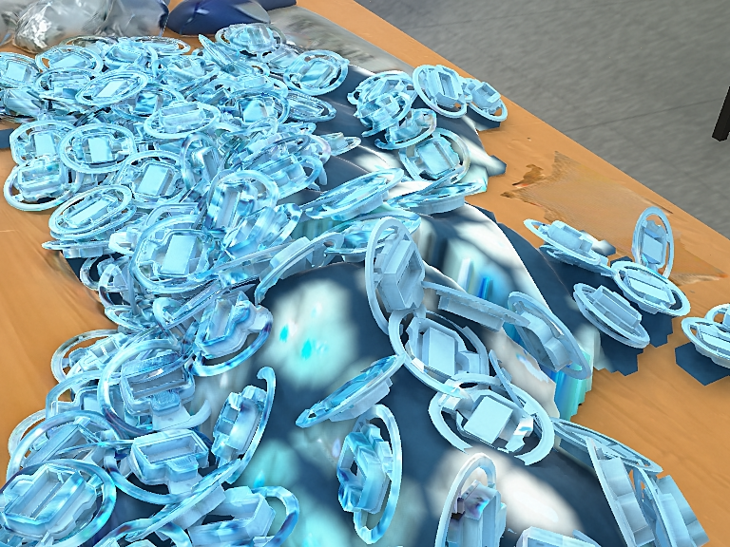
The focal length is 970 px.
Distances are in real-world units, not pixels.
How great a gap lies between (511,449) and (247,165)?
0.52 metres

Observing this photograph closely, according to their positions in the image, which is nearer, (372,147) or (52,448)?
(52,448)

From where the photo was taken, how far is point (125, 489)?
784 millimetres

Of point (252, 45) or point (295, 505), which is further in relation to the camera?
point (252, 45)

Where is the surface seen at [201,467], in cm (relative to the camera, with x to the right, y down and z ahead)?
(-14.0, 16.7, 82.7)

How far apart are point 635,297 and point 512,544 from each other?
1.763ft

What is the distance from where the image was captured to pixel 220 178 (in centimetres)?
103.8

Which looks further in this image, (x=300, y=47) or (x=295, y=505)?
(x=300, y=47)

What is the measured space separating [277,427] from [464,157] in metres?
0.73

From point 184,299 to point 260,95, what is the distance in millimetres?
473

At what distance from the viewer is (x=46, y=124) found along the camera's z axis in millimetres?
1381

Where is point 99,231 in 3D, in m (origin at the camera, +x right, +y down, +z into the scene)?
(-0.316, -0.050, 1.149)

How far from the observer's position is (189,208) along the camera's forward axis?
115.3 cm

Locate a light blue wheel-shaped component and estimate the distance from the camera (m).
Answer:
(491, 318), 0.852 m

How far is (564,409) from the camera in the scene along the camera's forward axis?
1.02 m

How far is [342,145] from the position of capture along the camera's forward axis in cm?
130.3

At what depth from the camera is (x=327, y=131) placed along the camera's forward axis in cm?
142.0

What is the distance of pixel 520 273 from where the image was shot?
99.4 centimetres
